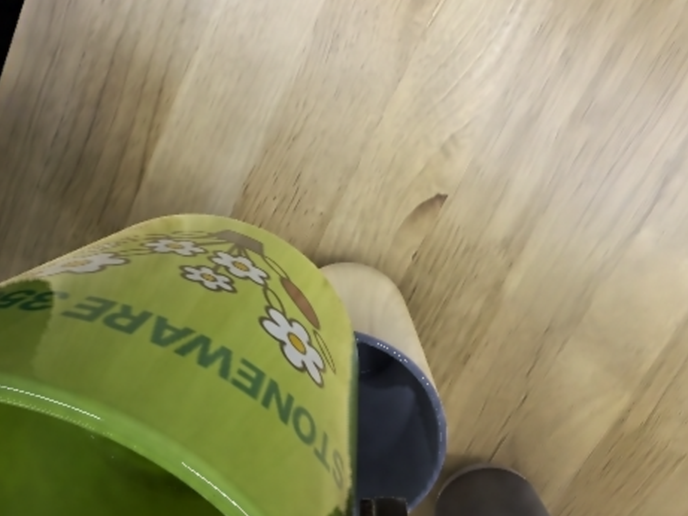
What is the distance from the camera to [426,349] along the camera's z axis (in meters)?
0.33

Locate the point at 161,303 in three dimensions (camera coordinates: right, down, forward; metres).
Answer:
(-0.026, 0.007, 0.083)

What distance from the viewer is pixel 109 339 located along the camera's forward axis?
0.225 feet

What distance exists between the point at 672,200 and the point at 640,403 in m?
0.12

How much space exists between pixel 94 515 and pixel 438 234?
22.0 cm

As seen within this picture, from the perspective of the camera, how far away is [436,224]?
0.31m

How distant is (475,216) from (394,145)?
59 millimetres

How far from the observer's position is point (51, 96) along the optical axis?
30.9 cm

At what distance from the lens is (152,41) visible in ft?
0.98

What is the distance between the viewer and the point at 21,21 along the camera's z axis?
301 millimetres

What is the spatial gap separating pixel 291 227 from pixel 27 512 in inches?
8.14

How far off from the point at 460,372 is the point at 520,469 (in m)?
0.07

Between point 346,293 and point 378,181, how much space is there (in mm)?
87

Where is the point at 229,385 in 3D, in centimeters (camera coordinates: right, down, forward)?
(-1.5, 1.6, 7.3)

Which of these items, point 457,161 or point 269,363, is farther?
point 457,161

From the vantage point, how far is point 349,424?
0.350 feet

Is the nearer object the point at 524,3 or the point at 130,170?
the point at 524,3

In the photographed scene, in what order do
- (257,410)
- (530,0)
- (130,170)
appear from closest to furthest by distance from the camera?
1. (257,410)
2. (530,0)
3. (130,170)

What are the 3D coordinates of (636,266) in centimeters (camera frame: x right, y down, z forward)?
(16.2, 0.5, 31.2)

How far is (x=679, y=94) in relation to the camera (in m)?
0.29

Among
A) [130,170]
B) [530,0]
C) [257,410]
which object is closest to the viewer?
[257,410]

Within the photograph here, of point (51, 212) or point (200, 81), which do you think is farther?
point (51, 212)

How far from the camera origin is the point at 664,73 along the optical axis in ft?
0.95
